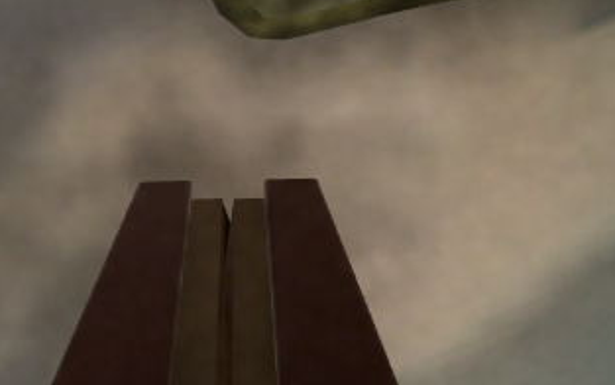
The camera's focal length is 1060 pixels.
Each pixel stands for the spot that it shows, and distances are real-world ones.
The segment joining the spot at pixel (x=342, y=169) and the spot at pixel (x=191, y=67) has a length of 2 cm.
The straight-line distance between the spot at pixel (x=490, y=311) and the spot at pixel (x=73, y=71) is 5 cm.
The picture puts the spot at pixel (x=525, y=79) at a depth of 10 cm.
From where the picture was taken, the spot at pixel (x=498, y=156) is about 10 cm away.
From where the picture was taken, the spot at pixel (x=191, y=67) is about 9 cm away.
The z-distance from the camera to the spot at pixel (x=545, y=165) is 11 cm.
